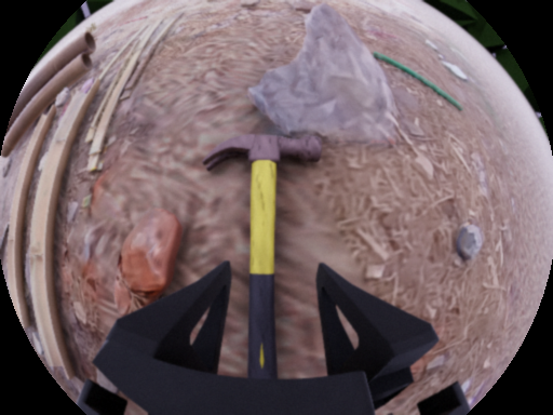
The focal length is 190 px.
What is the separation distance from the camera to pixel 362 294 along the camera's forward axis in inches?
2.59

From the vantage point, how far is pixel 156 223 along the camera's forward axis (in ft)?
0.45

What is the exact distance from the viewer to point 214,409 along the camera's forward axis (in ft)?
0.08

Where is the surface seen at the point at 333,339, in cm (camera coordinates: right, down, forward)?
(2.9, 6.7, 7.9)

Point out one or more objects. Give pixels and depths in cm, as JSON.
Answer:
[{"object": "bamboo strip", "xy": [136, 75], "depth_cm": 22.0}, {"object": "hammer", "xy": [261, 148], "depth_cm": 16.5}, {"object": "grey stone", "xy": [467, 250], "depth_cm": 14.9}, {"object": "pale bamboo half pole", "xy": [68, 144], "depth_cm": 17.0}]

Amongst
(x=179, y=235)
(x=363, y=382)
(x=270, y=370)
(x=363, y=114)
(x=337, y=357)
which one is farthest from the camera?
(x=363, y=114)

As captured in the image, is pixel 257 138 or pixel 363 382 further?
pixel 257 138

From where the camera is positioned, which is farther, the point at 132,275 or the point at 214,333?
the point at 132,275

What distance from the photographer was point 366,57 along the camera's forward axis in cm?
13.5

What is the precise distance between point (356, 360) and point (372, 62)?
0.23 meters

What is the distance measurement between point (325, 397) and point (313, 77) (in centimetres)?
22.2

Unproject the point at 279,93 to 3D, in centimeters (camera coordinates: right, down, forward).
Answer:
(0.3, -11.7, 17.5)

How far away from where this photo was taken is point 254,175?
0.16 meters

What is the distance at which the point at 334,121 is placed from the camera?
18.0 cm

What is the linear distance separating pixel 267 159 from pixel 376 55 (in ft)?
1.09

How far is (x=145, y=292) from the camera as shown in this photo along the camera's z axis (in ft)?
0.40

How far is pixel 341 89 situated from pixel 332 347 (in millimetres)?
202

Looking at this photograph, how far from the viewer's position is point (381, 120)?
175 mm
